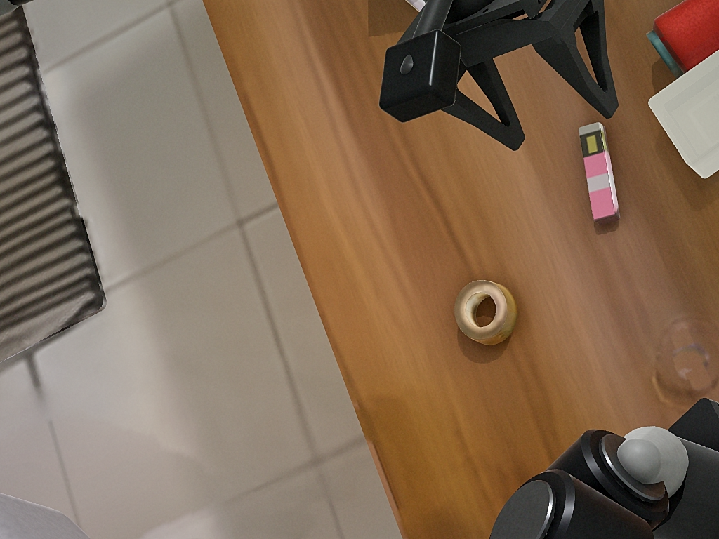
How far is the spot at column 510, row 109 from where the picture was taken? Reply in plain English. From the viewpoint of this photo, the spot at column 510, row 109 is 5.0ft away.
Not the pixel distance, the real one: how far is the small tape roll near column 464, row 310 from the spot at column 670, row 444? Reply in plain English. The small tape roll near column 464, row 310 and the spot at column 670, row 444 sit about 1.9ft from each other.
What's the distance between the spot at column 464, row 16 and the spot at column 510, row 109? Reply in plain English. Measured in 3D, the distance from the spot at column 464, row 16 to the spot at column 510, row 109 is 0.3ft.
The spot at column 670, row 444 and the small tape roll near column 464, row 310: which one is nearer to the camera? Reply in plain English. Of the spot at column 670, row 444 and the small tape roll near column 464, row 310, the lower depth value goes to the spot at column 670, row 444.
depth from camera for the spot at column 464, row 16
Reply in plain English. By my estimate, the spot at column 464, row 16 is 4.7ft from the camera.
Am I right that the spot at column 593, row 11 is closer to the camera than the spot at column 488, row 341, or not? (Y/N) Y
